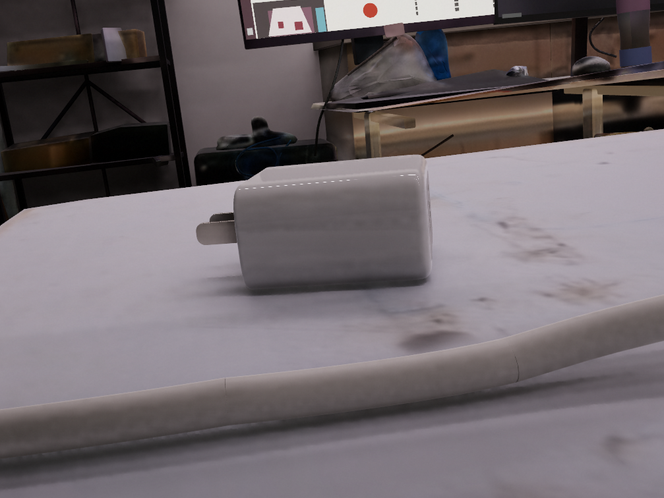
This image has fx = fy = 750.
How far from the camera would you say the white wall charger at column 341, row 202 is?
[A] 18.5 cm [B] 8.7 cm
A
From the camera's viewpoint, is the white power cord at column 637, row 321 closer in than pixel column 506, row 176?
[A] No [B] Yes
B
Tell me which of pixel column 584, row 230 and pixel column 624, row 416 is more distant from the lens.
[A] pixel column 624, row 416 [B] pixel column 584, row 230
B
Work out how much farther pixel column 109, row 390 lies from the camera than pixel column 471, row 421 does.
2.7 cm
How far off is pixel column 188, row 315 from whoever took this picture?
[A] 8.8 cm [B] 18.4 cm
B
